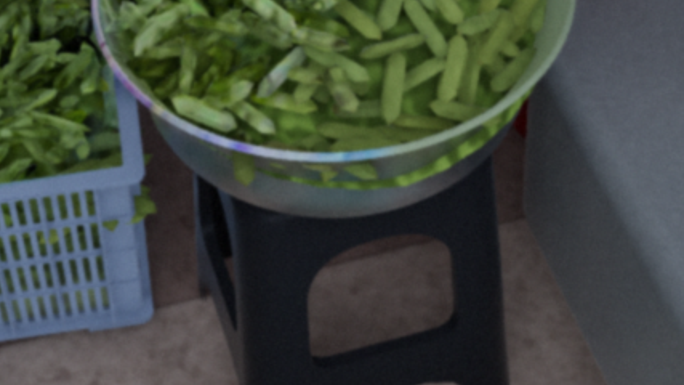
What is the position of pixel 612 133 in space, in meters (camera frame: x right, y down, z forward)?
(0.184, -0.040, 1.321)

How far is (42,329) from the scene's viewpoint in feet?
5.036

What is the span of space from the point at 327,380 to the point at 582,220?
21.6 cm

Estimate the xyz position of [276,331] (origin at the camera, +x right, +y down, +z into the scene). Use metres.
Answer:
(-0.046, 0.097, 1.347)

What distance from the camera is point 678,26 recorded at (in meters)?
1.385

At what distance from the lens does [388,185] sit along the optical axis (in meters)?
1.203

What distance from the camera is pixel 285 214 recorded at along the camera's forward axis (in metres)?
1.271

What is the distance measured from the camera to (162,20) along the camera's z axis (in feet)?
3.999

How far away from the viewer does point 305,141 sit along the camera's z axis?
119.5 cm

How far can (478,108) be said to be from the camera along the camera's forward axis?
1211 millimetres

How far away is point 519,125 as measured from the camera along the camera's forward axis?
1.657m

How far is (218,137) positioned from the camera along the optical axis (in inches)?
45.56

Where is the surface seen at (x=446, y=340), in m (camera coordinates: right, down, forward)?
(0.075, 0.108, 1.408)

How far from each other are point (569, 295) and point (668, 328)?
0.210 m

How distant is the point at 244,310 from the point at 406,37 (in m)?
0.259

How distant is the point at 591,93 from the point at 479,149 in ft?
0.481

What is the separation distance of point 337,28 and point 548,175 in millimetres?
296
